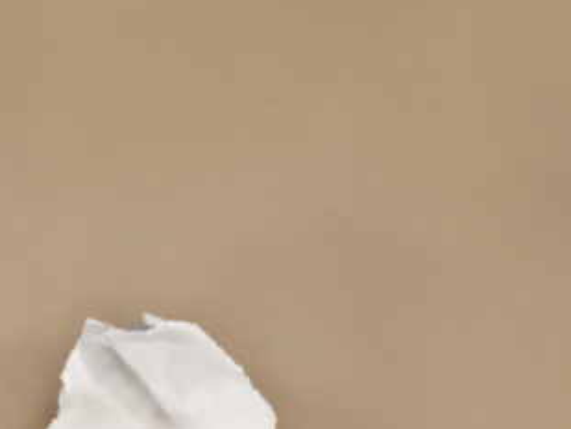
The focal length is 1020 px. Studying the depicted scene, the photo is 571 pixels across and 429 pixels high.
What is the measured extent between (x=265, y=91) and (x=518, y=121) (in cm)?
8.0

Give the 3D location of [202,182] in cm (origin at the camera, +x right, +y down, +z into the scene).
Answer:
(-2.5, -1.0, 30.5)

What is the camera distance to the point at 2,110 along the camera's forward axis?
0.981 feet

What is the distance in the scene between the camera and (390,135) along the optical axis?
0.324 metres

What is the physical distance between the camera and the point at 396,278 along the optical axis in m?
0.309

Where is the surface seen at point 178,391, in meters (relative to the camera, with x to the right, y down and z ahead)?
(-0.025, 0.042, 0.238)

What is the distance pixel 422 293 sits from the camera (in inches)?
12.16

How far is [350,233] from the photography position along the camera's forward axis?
12.21 inches

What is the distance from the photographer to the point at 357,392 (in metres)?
0.295

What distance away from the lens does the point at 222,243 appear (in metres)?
0.301

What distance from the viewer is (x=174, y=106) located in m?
0.311

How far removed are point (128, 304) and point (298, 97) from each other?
0.280ft

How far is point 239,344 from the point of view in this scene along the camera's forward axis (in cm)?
29.2

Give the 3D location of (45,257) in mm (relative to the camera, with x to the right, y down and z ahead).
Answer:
(-69, 13, 287)
